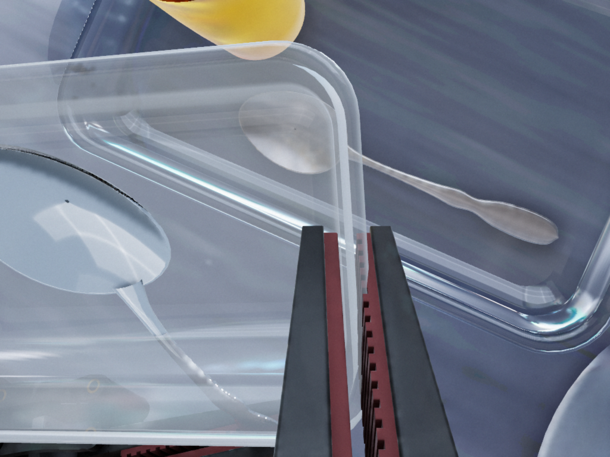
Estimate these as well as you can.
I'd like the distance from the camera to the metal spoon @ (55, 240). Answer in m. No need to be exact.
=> 0.18 meters.
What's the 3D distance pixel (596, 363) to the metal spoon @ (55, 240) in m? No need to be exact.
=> 0.25 meters.
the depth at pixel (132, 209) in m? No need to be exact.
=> 0.16 meters.
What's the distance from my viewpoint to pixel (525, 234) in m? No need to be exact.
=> 0.36 meters.
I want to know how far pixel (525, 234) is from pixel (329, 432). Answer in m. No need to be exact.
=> 0.27 meters.
